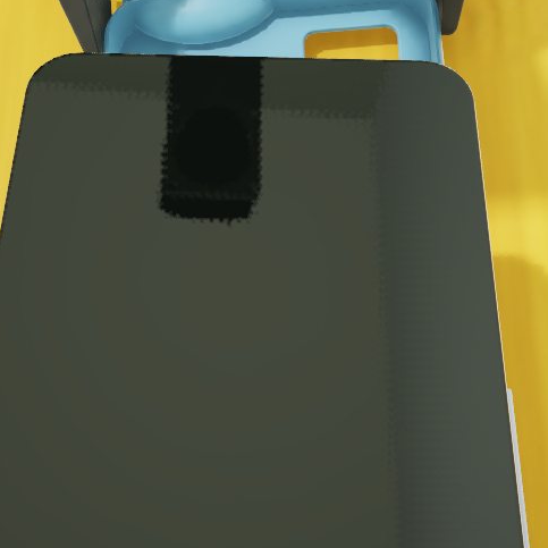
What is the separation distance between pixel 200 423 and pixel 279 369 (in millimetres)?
13

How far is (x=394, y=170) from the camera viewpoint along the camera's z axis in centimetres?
13.5

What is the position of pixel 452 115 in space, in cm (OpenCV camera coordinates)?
(2.9, -2.6, 14.0)

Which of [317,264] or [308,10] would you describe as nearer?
[317,264]

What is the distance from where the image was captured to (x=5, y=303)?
0.123 m

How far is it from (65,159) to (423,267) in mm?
57

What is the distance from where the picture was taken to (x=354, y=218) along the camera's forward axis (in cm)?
13.1

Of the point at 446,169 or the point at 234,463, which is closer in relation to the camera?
the point at 234,463

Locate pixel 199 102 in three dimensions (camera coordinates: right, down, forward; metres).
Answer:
(-0.012, -0.028, 0.140)

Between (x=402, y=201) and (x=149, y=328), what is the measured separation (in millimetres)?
43

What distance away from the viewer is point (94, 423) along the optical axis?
4.54 inches

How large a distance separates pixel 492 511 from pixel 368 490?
0.053 feet

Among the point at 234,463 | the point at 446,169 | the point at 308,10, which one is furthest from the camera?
the point at 308,10

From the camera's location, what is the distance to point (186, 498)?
0.365 ft

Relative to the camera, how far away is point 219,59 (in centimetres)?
14.4

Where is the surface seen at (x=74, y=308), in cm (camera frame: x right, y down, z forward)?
(-2.8, 0.5, 12.3)

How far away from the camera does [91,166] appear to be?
134 mm

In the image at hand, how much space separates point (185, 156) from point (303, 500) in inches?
2.20

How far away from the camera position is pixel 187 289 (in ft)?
0.408

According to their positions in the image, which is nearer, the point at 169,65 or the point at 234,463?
the point at 234,463

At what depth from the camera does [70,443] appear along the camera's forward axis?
114 millimetres

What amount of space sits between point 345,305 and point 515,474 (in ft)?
0.105

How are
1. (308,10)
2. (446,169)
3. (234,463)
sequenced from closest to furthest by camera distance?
(234,463), (446,169), (308,10)
